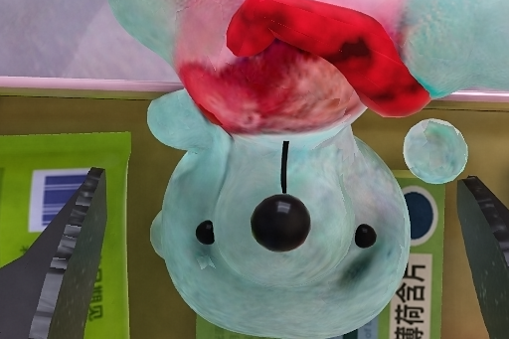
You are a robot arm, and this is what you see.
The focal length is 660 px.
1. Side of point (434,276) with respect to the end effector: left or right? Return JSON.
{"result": "right"}
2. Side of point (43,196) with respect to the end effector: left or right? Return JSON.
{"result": "left"}
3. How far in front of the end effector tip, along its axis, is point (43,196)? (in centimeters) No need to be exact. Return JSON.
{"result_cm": 1}
